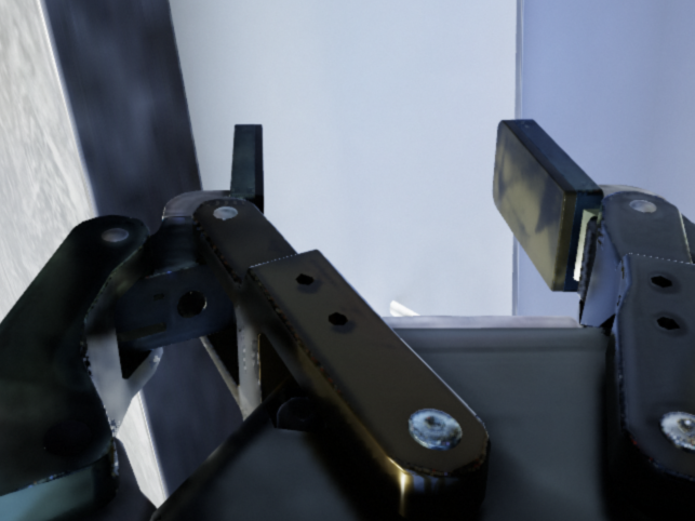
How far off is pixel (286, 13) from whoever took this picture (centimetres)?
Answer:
23.1 centimetres
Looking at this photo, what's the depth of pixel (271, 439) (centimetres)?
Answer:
8.3 centimetres
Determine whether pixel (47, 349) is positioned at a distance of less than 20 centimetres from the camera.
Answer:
yes
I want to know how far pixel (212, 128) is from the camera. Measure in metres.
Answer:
0.229 metres
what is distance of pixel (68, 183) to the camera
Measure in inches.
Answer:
8.0 inches
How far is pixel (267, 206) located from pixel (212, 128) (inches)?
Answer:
1.6 inches
